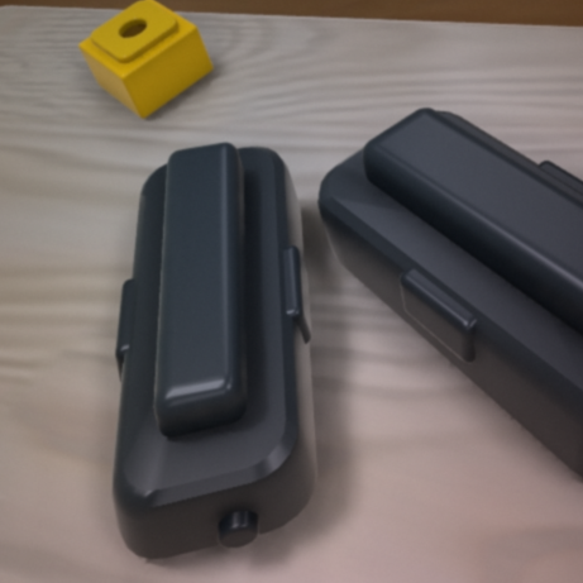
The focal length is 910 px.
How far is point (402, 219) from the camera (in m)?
0.22
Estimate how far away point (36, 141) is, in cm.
32.3
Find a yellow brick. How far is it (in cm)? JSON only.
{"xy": [132, 70], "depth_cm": 30.1}
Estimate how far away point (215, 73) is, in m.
0.32
